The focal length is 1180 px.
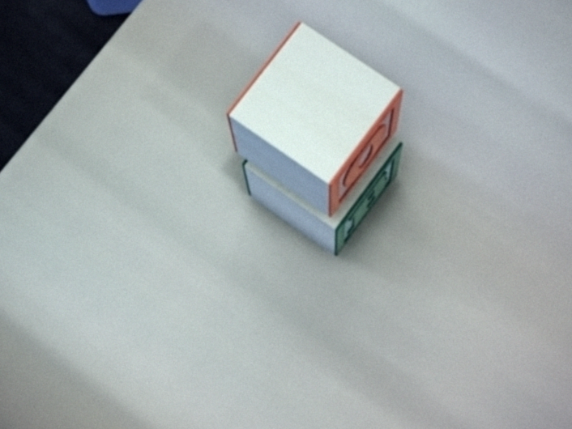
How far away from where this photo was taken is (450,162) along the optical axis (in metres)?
0.331

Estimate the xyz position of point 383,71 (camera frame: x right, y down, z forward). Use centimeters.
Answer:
(2.8, -4.1, 33.9)

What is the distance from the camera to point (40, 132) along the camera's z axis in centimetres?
33.8

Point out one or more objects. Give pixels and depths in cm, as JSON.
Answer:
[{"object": "letter block", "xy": [330, 229], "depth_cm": 30.0}]

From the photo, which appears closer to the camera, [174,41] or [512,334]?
[512,334]

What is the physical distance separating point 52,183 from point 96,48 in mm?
956

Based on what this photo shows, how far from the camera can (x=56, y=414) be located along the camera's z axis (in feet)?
1.039

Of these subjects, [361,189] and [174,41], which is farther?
[174,41]

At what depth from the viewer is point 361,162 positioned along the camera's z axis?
0.290 metres

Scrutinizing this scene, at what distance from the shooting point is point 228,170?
0.333m

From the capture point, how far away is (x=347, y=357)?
31.8 cm

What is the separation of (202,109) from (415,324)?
0.086m

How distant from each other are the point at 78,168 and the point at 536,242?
0.129m

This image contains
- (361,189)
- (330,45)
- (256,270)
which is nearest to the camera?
(330,45)

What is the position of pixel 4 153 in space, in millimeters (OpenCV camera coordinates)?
(-294, -64, 1237)

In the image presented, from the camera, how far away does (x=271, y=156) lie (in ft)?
0.927

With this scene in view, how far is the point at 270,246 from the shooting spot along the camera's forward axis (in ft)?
1.072

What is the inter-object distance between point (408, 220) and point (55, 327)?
3.98 inches
